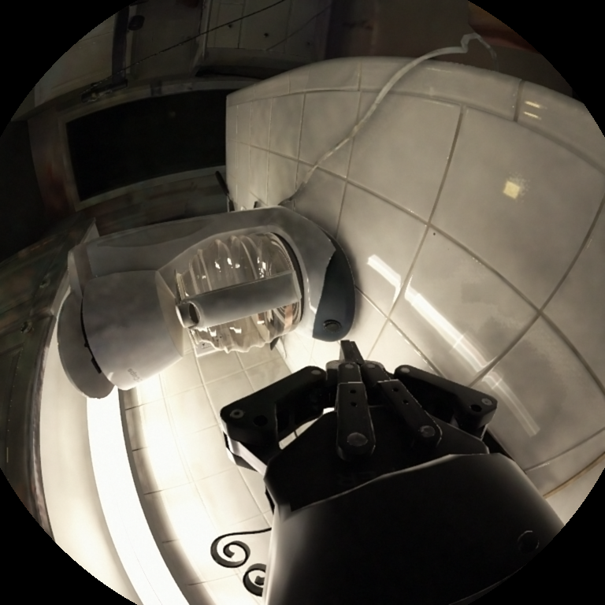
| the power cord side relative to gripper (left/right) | right |
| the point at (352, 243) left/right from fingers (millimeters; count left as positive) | -22 |
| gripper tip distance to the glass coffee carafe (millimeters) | 91 |
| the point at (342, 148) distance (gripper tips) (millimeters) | 213 |
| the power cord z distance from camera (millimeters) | 173 |
